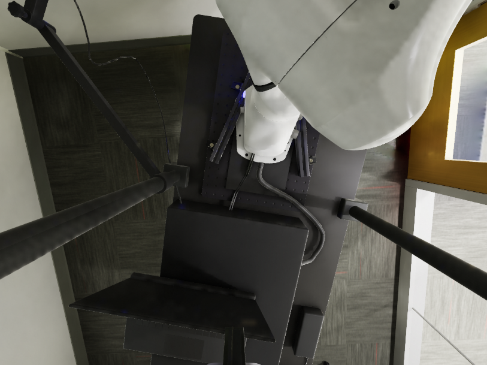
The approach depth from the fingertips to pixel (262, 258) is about 0.40 m.
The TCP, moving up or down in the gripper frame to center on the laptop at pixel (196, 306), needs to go 0.12 m down.
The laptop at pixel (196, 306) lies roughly 0.31 m from the fingertips.
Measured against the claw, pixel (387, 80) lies right.
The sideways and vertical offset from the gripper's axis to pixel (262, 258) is 0.07 m right and 0.06 m down.
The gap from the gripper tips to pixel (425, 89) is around 0.25 m.
